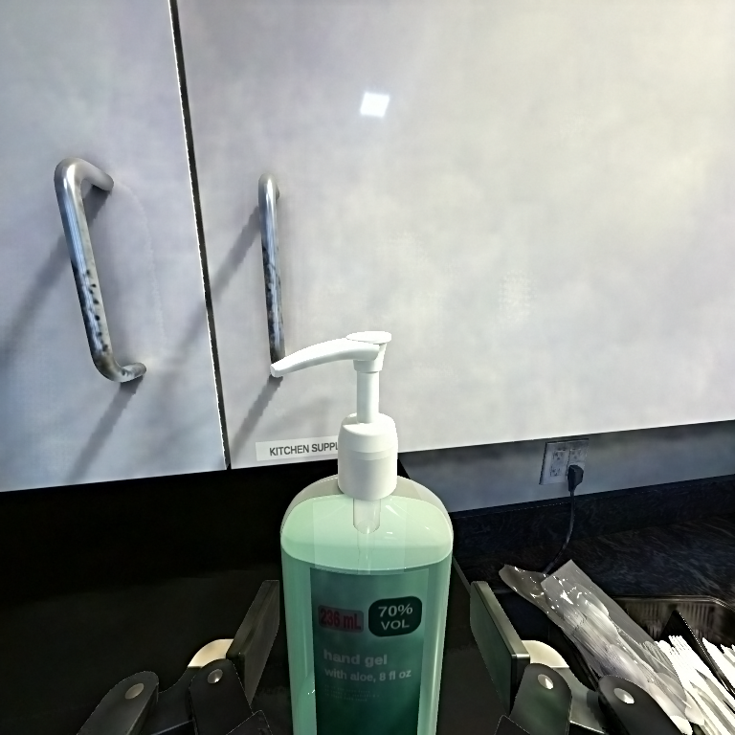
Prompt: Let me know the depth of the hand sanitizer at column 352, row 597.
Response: around 10.9 centimetres

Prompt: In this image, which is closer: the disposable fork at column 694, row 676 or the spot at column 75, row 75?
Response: the spot at column 75, row 75

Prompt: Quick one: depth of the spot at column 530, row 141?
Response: around 18.5 centimetres

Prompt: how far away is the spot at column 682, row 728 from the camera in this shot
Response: around 34.7 centimetres

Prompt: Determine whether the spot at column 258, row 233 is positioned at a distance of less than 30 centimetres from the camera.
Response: yes

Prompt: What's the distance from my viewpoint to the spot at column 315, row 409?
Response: around 19.7 centimetres

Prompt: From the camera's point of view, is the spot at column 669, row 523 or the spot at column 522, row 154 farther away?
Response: the spot at column 669, row 523

